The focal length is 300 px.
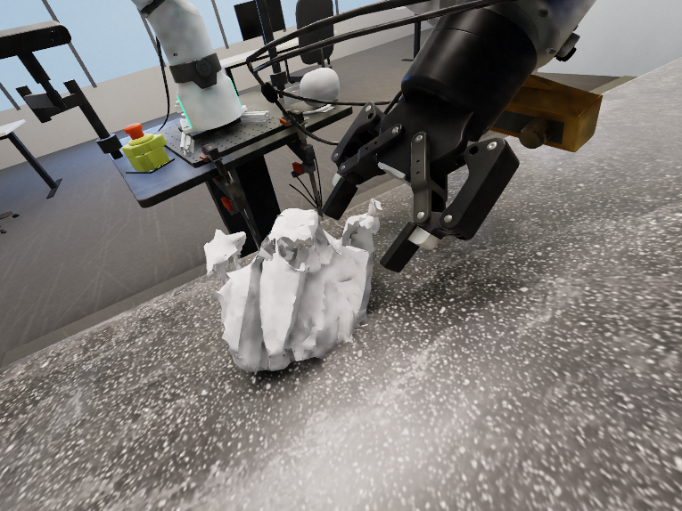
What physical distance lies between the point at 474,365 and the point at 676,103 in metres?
0.507

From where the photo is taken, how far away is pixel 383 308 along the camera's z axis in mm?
245

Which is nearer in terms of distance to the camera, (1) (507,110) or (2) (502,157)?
(2) (502,157)

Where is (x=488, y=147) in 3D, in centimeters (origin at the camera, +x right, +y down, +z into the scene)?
(8.5, -6.3, 19.3)

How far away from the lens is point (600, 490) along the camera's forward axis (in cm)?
14.9

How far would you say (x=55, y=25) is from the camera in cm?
52.2

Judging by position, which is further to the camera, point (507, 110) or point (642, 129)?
point (642, 129)

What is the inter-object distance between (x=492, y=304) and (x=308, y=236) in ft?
0.491

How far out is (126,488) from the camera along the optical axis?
15.8cm

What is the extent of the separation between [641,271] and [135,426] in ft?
1.258

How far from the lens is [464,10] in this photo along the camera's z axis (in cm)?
18.5

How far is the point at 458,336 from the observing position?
21.9cm

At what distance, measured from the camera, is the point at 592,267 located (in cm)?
25.6

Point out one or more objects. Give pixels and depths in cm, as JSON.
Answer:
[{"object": "white paper trash", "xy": [264, 333], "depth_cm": 17.9}]

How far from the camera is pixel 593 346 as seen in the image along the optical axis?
20.5 centimetres

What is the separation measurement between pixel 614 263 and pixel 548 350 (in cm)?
10.7

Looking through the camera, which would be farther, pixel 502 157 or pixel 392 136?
pixel 392 136

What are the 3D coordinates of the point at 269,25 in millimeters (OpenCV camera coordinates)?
(-229, -692, 918)
